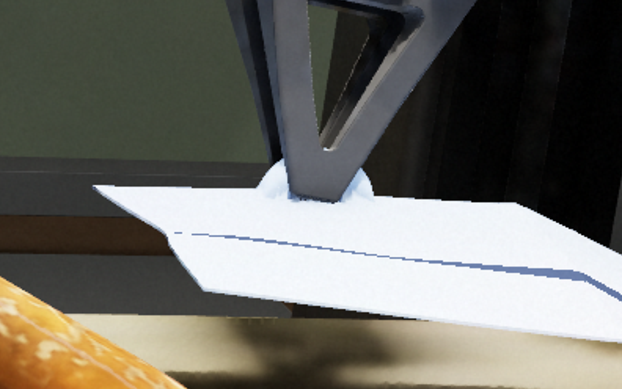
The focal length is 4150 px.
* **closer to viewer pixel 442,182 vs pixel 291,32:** Pixel 291,32
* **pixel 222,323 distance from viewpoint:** 1.30 m
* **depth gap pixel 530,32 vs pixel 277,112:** 0.51 m
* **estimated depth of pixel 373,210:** 1.21 m
